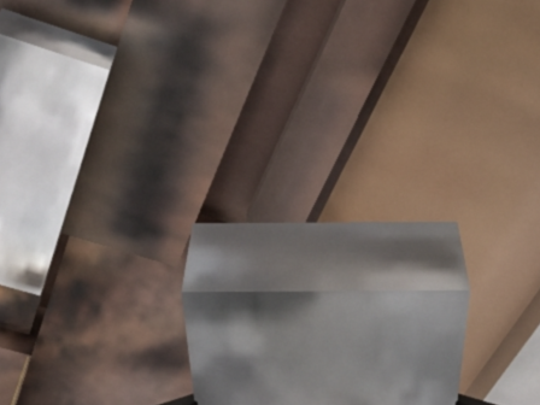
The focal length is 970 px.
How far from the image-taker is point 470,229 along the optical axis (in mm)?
310

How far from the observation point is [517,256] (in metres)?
0.316

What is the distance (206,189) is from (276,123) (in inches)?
1.06

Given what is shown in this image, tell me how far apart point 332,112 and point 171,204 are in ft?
0.169

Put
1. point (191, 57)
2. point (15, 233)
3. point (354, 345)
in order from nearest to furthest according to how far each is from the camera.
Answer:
point (354, 345) → point (191, 57) → point (15, 233)

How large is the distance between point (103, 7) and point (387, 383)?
0.123 metres

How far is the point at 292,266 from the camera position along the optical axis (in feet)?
0.511

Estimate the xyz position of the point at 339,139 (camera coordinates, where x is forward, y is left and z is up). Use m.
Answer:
(0.266, -0.019, 0.017)

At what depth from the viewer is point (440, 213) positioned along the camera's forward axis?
30.6cm

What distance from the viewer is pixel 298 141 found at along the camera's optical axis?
0.877ft

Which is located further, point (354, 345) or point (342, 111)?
point (342, 111)

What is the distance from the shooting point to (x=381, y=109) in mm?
284

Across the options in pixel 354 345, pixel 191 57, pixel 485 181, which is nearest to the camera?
pixel 354 345

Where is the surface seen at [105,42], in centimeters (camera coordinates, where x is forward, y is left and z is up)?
(24.3, 4.1, 4.0)

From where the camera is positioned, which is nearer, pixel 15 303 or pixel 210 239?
pixel 210 239

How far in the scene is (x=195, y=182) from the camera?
0.266 metres

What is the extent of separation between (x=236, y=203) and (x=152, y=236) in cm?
2.7

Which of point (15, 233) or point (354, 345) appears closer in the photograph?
point (354, 345)

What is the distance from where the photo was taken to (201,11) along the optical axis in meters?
0.235

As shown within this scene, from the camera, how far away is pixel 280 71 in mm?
260

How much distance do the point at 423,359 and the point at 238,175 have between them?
0.131 meters

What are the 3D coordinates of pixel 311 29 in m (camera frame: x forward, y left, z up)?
(0.252, -0.011, 0.045)

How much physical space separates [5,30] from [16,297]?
3.80 inches
